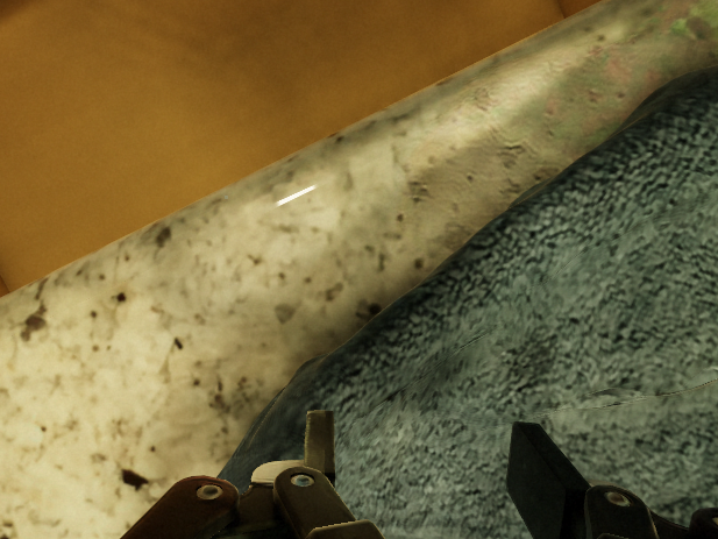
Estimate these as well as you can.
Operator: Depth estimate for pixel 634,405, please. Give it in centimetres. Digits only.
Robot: 19.0
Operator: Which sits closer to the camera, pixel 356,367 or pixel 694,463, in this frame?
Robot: pixel 356,367
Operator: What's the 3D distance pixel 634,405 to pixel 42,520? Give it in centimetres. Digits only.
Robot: 21.8
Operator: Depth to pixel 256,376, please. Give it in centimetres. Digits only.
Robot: 19.5
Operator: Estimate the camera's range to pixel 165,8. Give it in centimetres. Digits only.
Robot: 33.7
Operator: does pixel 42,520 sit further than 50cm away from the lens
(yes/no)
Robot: no
